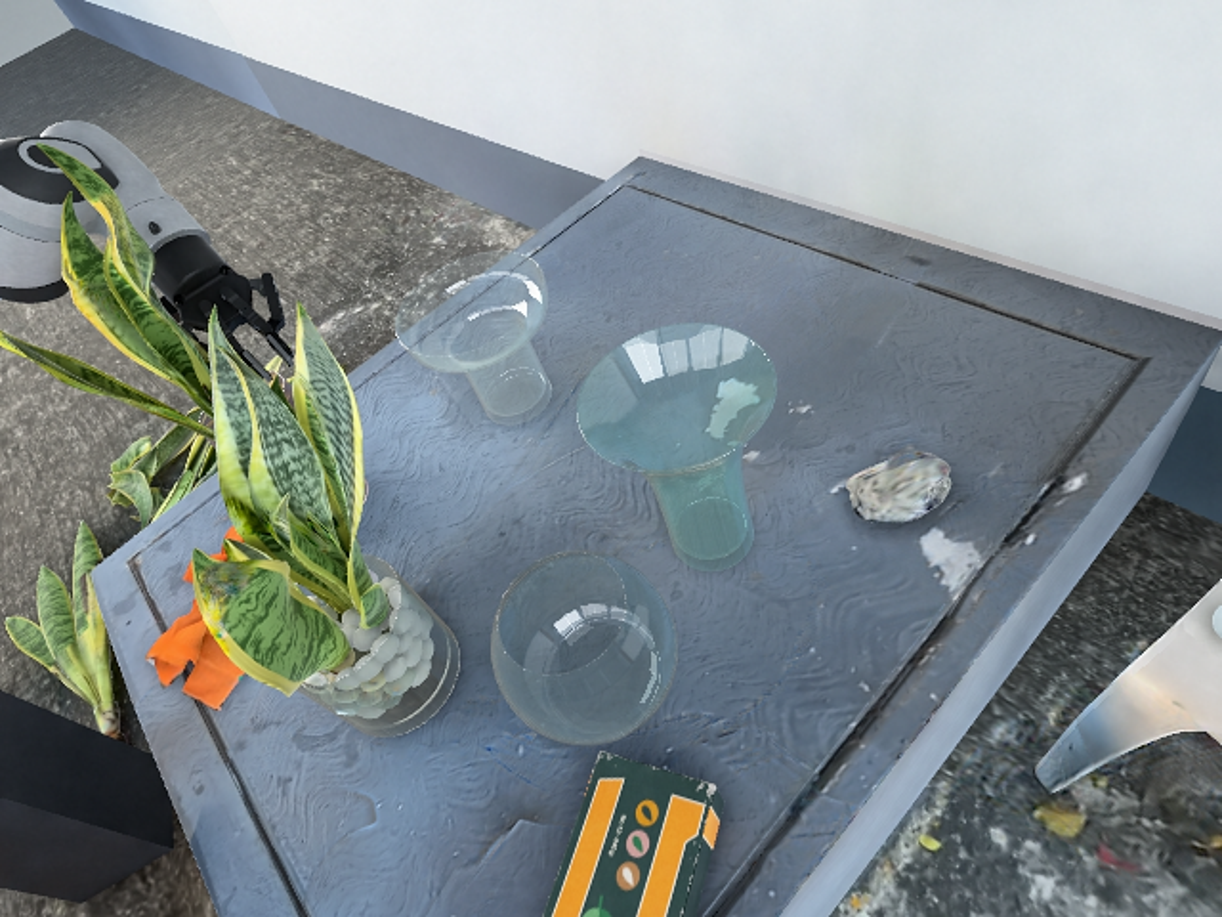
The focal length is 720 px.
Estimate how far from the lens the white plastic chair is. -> about 51.2 centimetres
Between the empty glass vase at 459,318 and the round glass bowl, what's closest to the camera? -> the round glass bowl
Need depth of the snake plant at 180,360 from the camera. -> about 75.4 centimetres
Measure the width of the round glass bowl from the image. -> about 15.8 centimetres
